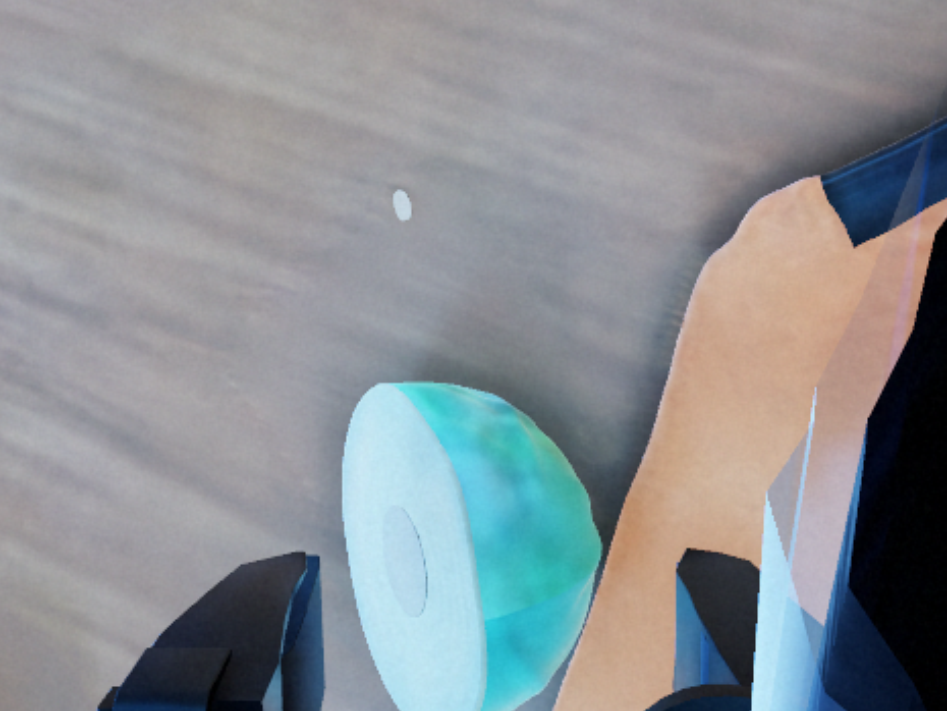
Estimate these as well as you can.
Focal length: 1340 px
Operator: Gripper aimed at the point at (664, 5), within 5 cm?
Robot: no
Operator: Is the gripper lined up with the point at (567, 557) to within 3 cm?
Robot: yes
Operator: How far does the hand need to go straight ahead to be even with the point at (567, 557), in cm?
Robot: 0.7
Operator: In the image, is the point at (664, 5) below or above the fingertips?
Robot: above
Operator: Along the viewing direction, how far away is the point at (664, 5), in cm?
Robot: 22.2
